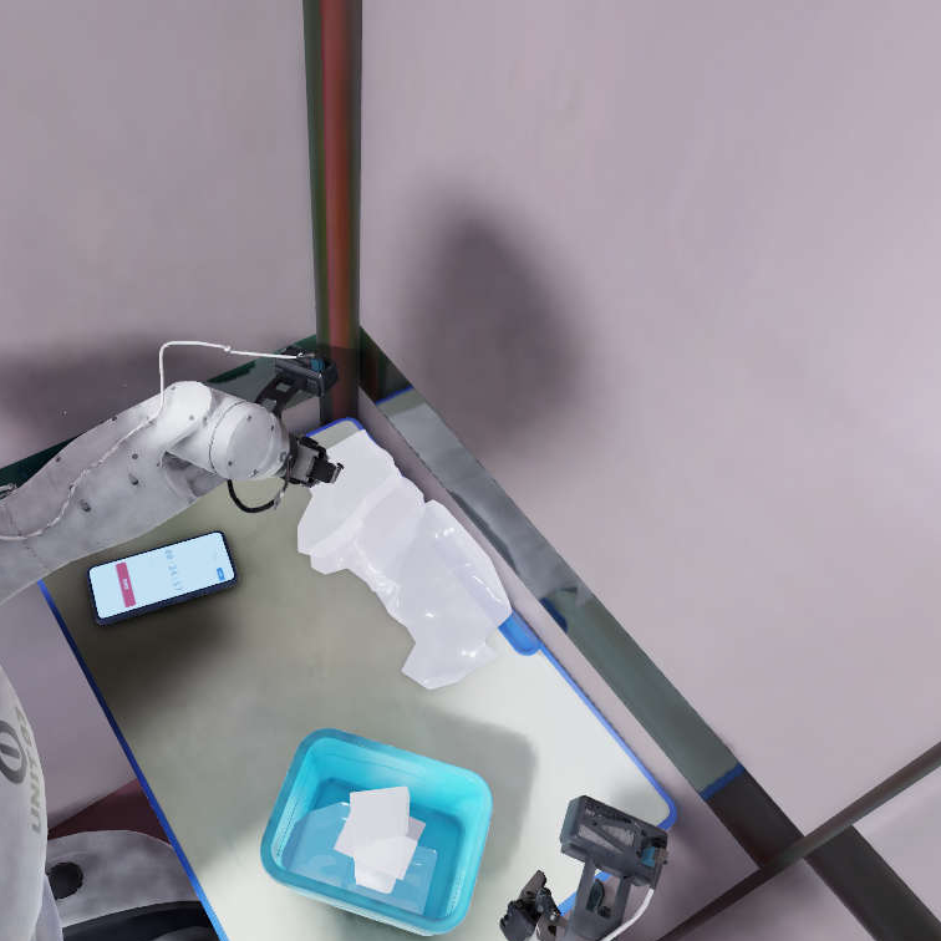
How much length does the smartphone near column 212, row 568 have, in mm? Answer in JSON. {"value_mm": 165}
Tell which is farther away: the teal plastic bin near column 457, row 807 or the smartphone near column 212, row 568. Answer in JSON. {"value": "smartphone"}
